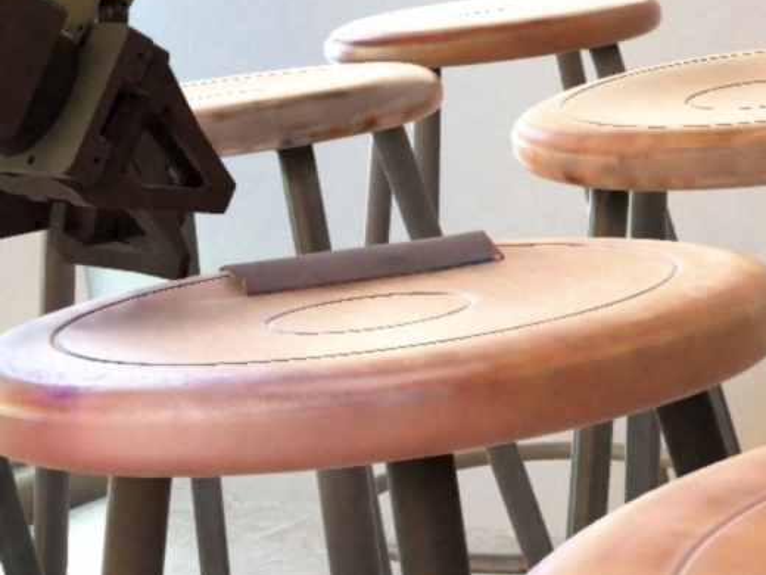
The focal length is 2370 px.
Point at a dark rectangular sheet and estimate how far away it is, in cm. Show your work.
Pixel: (258, 272)
Opposite edges: (243, 280), (496, 245)
Apparent span = √((496 - 243)² + (280 - 245)²) = 255 px
Real span ≈ 11.3 cm
Depth = focal length × real span / apparent span = 2370 × 11.3 / 255 = 105.0 cm
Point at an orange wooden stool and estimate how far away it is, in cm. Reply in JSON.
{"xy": [386, 357], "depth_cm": 82.5}
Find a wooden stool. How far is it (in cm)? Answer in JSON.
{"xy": [242, 108], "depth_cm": 157.9}
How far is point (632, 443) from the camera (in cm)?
163.0
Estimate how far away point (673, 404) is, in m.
0.984
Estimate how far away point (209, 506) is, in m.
1.951
